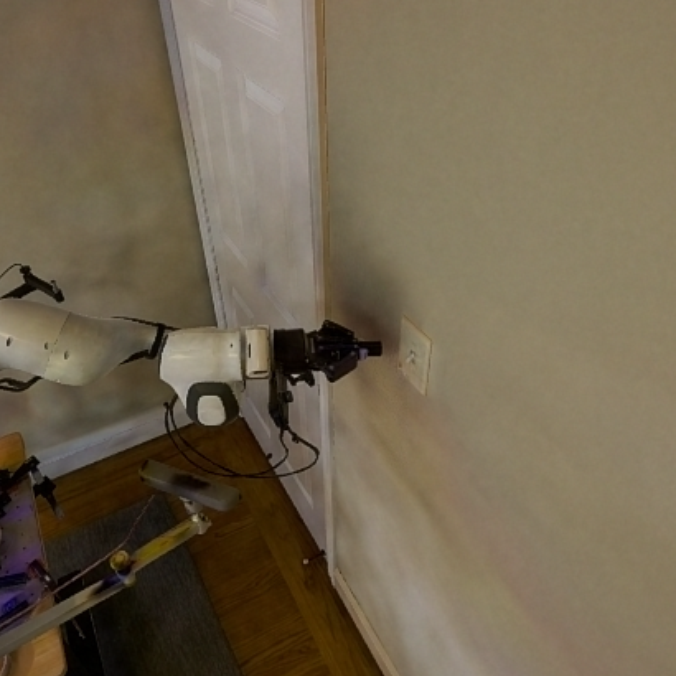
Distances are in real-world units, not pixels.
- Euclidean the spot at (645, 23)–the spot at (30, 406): 2.2 metres
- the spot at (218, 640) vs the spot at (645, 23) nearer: The spot at (645, 23)
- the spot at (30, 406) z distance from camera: 2.1 metres
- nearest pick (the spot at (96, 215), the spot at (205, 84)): The spot at (205, 84)
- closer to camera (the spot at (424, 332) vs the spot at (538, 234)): The spot at (538, 234)
